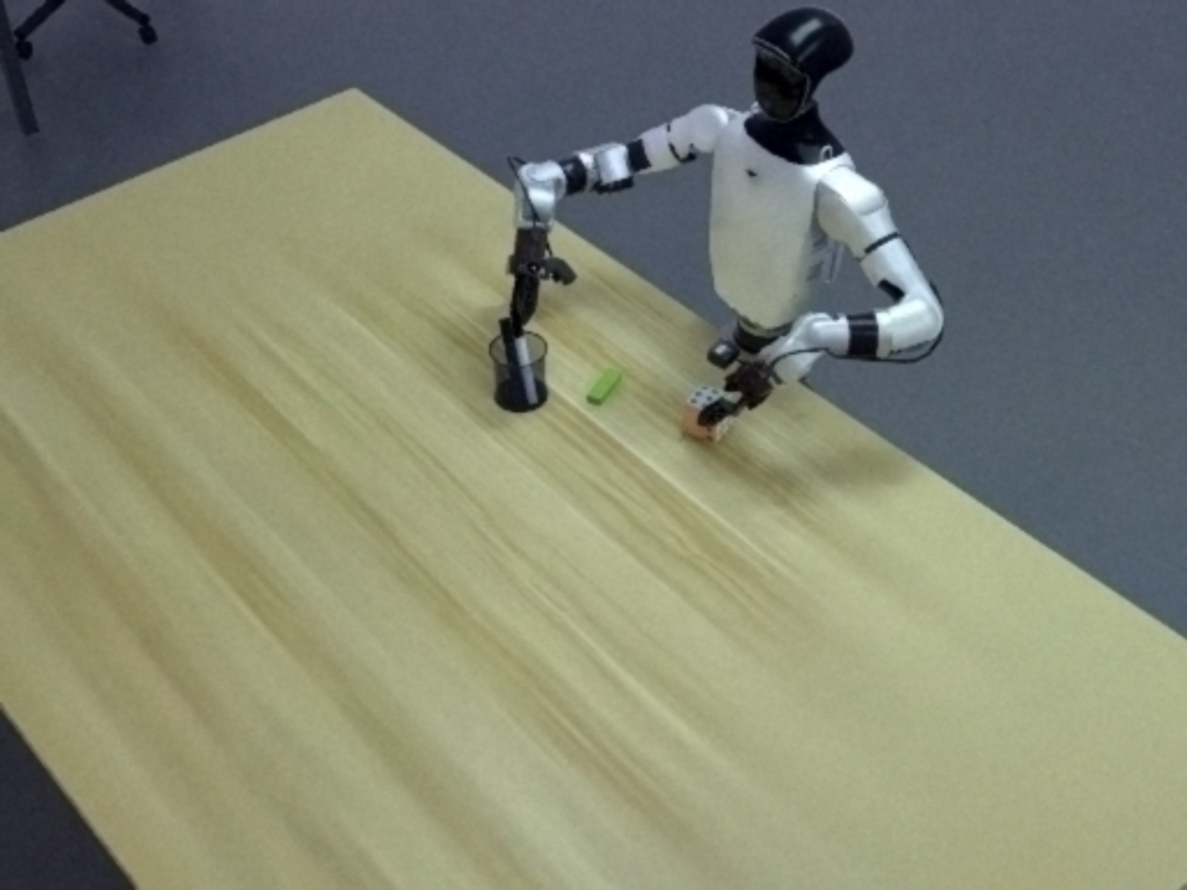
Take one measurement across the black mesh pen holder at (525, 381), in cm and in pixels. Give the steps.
Physical span ≈ 7.5 cm
Edge pixels: (494, 373), (544, 371)
Span in pixels = √((544 - 494)² + (373 - 371)²) = 50 px
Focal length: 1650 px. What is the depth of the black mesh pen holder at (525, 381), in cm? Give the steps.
Distance from the camera = focal length × physical span / span in pixels = 1650 × 7.5 / 50 = 247.5 cm
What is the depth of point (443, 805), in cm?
194.5
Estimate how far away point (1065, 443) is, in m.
3.57
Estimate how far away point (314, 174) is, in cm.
296.7
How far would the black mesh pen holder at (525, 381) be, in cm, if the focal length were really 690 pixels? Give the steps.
Distance from the camera = focal length × physical span / span in pixels = 690 × 7.5 / 50 = 103.5 cm
